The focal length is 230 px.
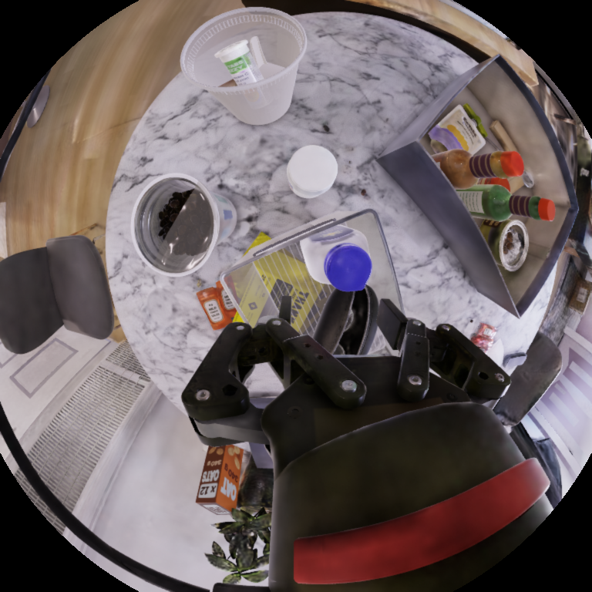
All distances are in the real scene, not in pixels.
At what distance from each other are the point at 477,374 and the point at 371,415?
5.7 centimetres

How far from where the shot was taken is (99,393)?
763mm

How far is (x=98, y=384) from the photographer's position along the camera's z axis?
0.82 m

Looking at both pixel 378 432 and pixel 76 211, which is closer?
pixel 378 432

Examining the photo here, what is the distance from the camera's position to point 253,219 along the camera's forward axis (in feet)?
1.00

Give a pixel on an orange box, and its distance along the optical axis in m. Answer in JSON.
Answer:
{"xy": [216, 496], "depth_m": 0.384}

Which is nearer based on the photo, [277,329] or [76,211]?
[277,329]

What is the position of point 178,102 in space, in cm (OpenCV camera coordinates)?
(-17.7, -29.3, 22.8)

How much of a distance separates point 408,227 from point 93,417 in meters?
1.32

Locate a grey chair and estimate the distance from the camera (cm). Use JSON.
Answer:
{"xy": [72, 262], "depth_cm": 59.3}

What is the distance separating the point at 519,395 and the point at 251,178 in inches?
44.45

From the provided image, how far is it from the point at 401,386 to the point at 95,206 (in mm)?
1602

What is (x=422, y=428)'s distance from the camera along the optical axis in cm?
3.4

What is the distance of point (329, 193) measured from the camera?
0.955 feet

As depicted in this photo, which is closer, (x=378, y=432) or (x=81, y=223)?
(x=378, y=432)

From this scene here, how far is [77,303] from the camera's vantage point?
25.90 inches

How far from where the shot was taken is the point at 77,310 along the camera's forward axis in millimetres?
669

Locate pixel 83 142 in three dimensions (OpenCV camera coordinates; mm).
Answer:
(-1322, -952, 761)

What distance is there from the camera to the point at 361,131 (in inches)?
10.06
